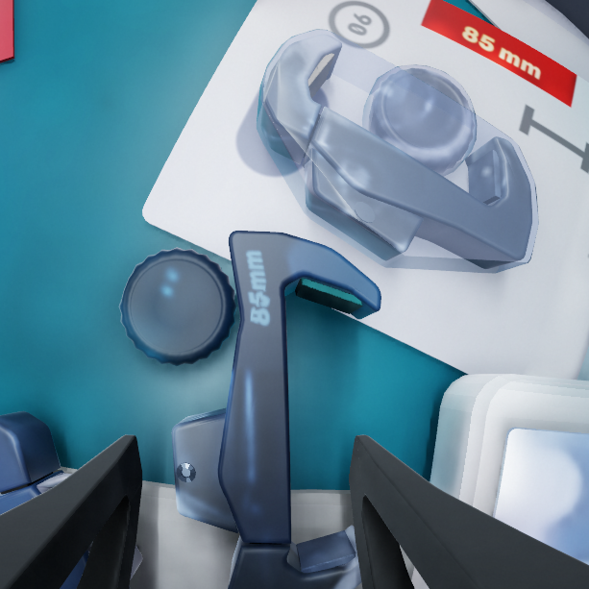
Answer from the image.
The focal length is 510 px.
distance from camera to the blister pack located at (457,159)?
129 millimetres.

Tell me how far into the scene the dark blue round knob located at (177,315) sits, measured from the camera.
132 millimetres.

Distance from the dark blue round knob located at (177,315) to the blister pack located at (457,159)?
87 millimetres.

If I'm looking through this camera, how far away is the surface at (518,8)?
165 millimetres.

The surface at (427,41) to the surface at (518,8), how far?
51 millimetres.

